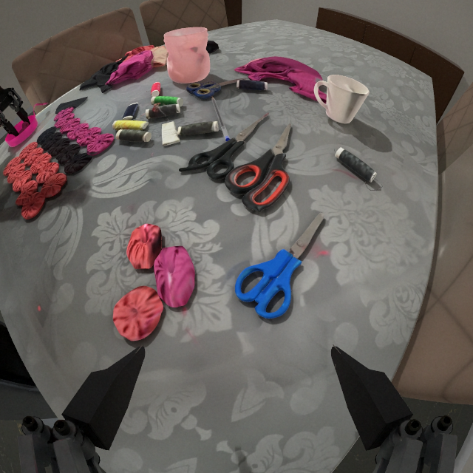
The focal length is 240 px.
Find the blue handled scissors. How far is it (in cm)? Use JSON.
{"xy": [269, 292], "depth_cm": 20.5}
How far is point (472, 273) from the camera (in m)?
0.165
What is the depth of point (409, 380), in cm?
16.7
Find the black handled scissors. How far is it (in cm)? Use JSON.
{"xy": [227, 153], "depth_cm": 29.3}
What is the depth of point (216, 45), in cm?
52.1
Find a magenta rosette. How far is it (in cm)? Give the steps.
Location: (173, 261)
Opposite edges: (156, 279), (195, 273)
Apparent span = √((195 − 156)² + (279 − 273)²) = 39 px
Real span ≈ 3.7 cm
Depth = focal length × real span ÷ apparent span = 240 × 3.7 ÷ 39 = 22.8 cm
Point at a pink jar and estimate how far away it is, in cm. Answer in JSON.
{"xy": [190, 44], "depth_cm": 33.8}
